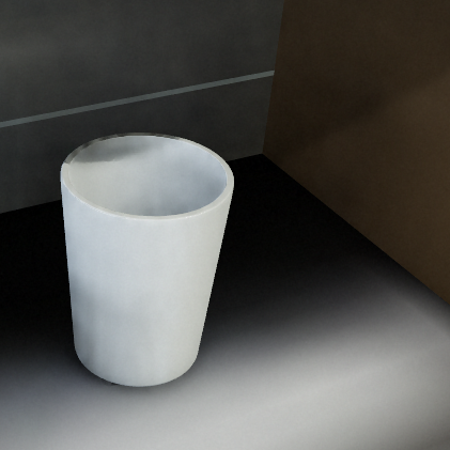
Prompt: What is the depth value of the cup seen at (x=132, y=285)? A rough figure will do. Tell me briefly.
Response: Maybe 47 cm.

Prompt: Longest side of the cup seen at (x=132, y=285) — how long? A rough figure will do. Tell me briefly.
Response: My estimate is 13 cm.

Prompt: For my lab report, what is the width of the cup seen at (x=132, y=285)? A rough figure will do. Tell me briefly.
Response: Approximately 7 cm.

